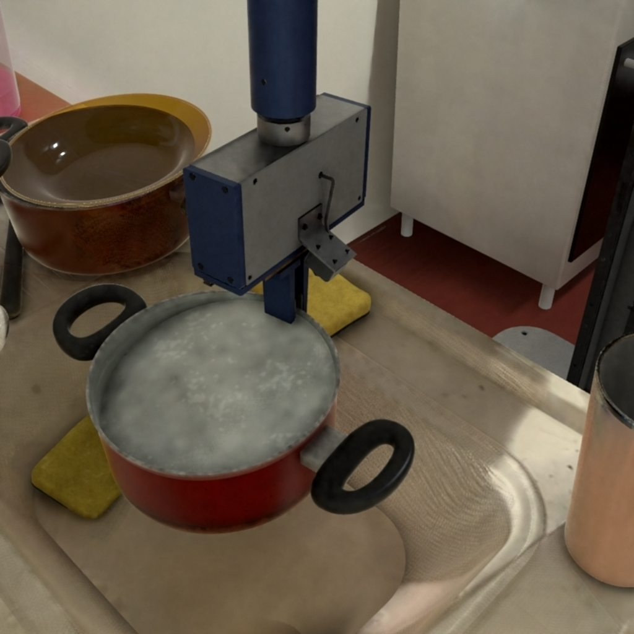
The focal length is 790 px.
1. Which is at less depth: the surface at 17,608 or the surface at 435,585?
The surface at 17,608.
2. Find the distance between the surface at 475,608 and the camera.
529 mm.
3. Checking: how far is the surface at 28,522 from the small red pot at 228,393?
252 mm.
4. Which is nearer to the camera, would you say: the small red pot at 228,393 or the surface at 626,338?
The surface at 626,338.
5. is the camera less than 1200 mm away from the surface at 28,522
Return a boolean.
True
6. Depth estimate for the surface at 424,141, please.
2030 mm.
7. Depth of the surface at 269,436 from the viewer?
552 mm.
